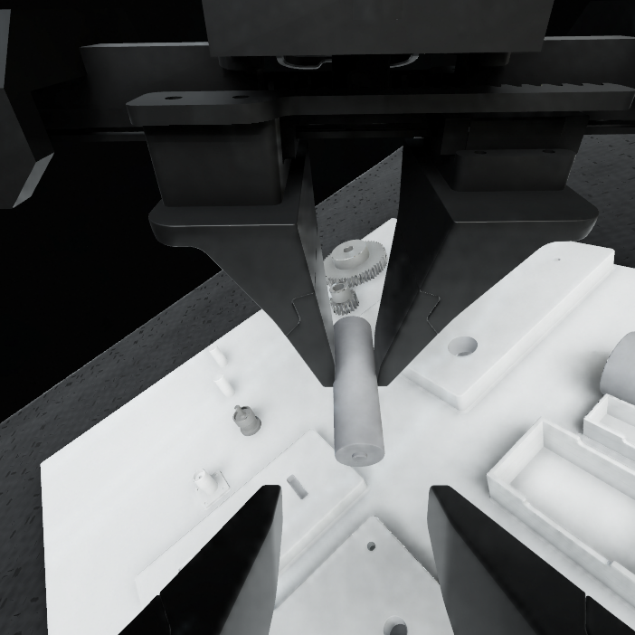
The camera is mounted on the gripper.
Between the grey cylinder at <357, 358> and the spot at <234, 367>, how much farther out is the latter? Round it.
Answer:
19 cm
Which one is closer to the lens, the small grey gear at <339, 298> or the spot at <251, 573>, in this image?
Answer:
the spot at <251, 573>
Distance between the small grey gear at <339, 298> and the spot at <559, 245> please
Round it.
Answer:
16 cm
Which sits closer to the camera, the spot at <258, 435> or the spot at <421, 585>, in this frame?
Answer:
the spot at <421, 585>
